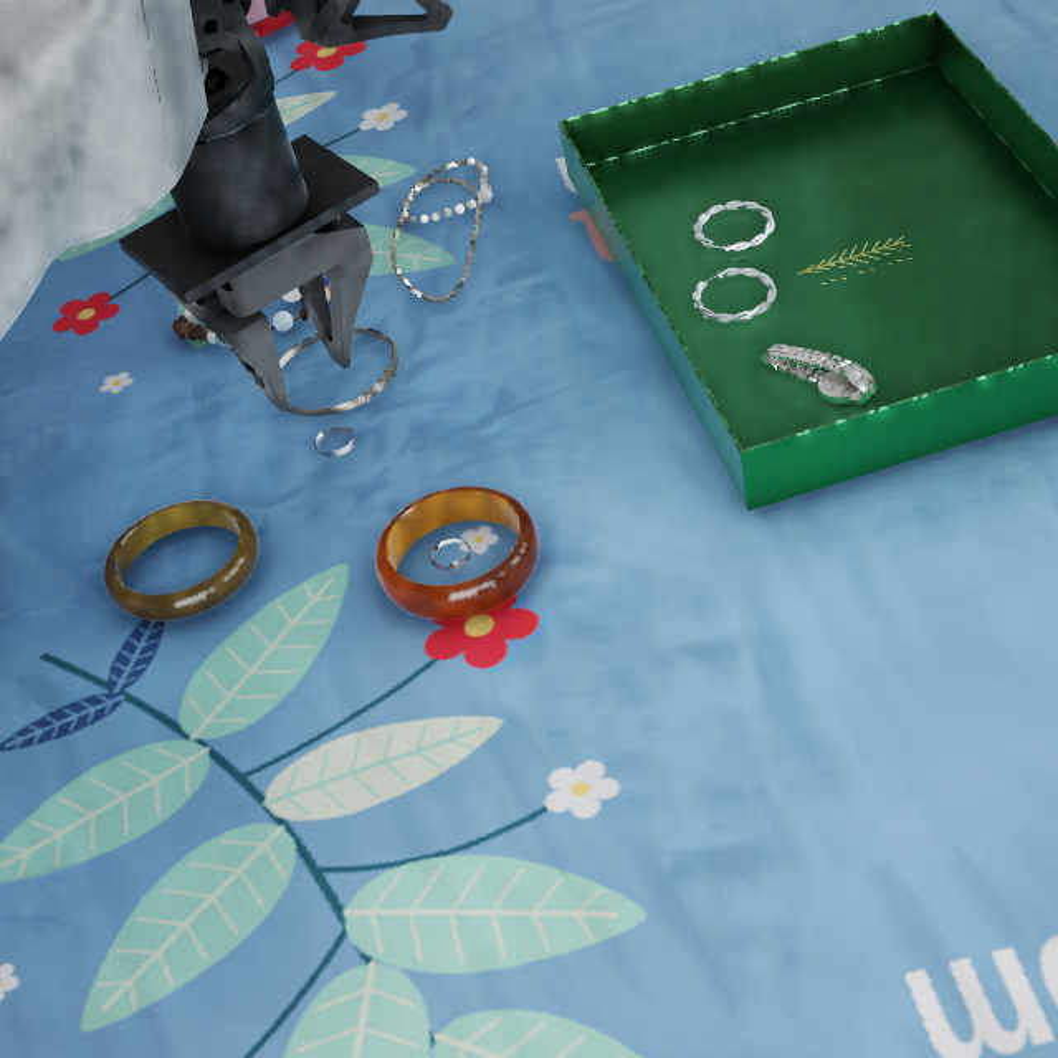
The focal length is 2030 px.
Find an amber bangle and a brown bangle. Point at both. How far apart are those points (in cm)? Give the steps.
Amber bangle: pixel (404, 590), depth ≈ 88.4 cm
Brown bangle: pixel (136, 607), depth ≈ 92.1 cm
Difference in the image plane ≈ 12.4 cm
Depth difference = 92.1 - 88.4 = 3.7 cm
Distance = √(difference in the image plane² + depth difference²) = √(12.4² + 3.7²) = 12.9 cm
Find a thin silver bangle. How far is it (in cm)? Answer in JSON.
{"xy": [349, 405], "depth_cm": 101.4}
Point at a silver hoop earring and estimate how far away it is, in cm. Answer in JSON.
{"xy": [741, 248], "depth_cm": 104.3}
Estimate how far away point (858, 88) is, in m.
1.138
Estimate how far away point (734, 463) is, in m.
0.904
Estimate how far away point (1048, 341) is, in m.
0.952
